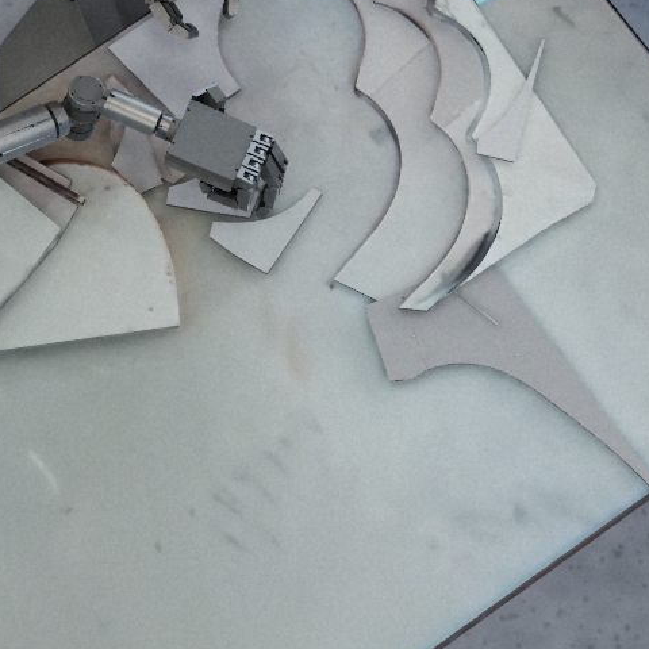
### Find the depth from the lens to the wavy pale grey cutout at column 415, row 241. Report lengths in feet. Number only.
15.0

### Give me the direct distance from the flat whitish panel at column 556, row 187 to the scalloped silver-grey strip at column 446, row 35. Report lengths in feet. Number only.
1.1

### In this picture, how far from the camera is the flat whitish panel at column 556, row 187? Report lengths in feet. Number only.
15.0

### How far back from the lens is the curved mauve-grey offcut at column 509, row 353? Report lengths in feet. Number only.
14.7

